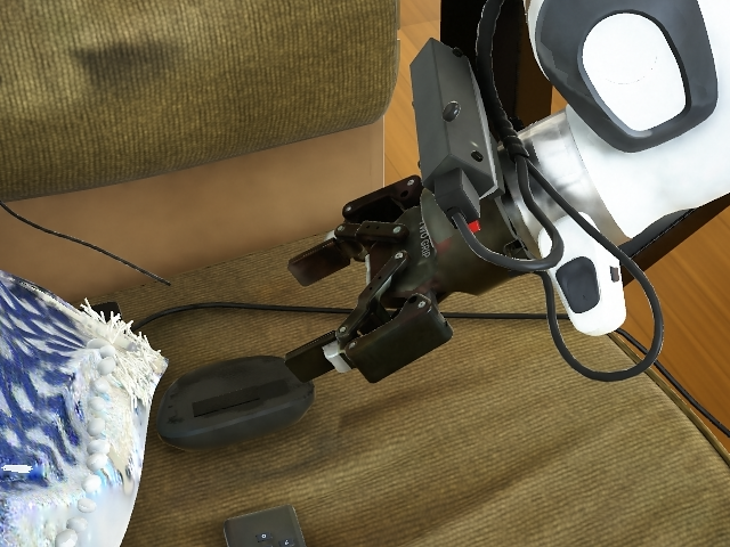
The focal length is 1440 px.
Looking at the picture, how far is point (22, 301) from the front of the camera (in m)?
0.947

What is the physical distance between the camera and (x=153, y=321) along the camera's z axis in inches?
42.61

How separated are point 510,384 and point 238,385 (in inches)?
7.25

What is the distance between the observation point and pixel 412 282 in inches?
33.95

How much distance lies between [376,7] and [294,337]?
9.87 inches

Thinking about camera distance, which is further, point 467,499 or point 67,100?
point 67,100

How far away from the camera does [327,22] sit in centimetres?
104.7

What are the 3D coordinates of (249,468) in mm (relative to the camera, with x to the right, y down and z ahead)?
(-76, 128, 948)

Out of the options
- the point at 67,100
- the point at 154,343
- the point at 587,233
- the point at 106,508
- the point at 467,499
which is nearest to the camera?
the point at 587,233

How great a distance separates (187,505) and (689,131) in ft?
1.287

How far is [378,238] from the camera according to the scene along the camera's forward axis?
0.908 meters

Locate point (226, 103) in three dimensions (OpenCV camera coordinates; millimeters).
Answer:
(-100, -123, 1044)

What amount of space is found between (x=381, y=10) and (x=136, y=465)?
0.386m

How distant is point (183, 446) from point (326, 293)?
197 mm

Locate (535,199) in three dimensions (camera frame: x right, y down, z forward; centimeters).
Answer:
(9.8, -4.2, 82.7)

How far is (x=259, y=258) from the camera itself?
1137mm

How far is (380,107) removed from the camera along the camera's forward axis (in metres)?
1.125

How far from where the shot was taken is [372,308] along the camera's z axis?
866 mm

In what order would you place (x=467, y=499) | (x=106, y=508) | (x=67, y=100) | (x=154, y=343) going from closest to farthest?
1. (x=106, y=508)
2. (x=467, y=499)
3. (x=67, y=100)
4. (x=154, y=343)

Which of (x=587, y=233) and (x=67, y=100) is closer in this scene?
(x=587, y=233)

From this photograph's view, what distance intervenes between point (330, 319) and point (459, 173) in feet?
1.048

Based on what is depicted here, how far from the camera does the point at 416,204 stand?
0.930 meters

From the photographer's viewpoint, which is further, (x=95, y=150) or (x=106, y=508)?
(x=95, y=150)
